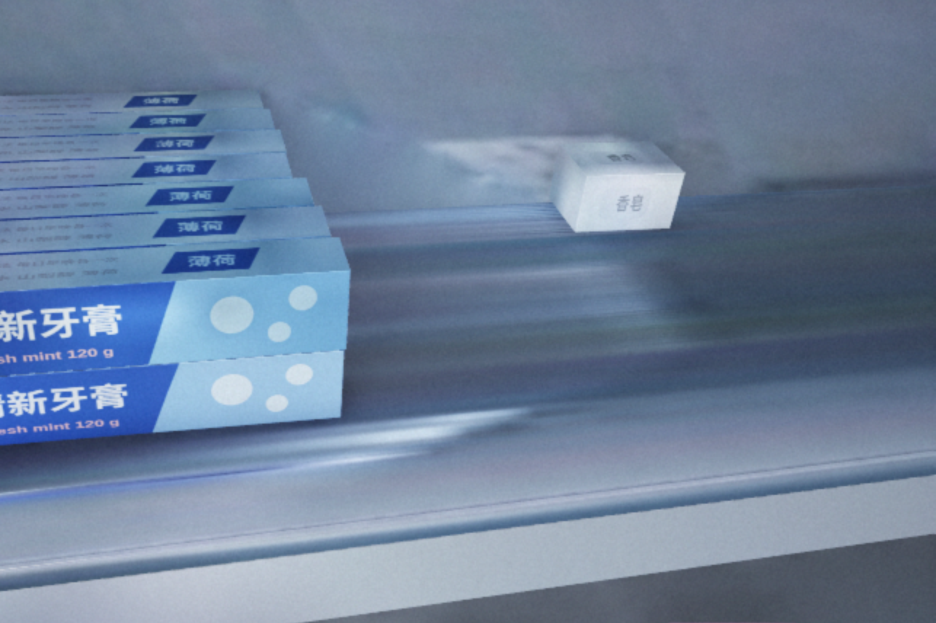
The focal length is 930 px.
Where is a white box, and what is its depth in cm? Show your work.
Location: (584, 197)
Endpoints: (550, 188), (681, 185)
Size in the image = √((681 − 550)² + (188 − 185)²) = 131 px
True size ≈ 8.5 cm
Distance = focal length × true size ÷ size in the image = 930 × 8.5 ÷ 131 = 60.3 cm
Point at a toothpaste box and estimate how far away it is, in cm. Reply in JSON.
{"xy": [111, 104], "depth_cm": 52.4}
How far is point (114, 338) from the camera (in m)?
0.386
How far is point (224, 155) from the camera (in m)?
0.479
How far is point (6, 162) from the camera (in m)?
0.458
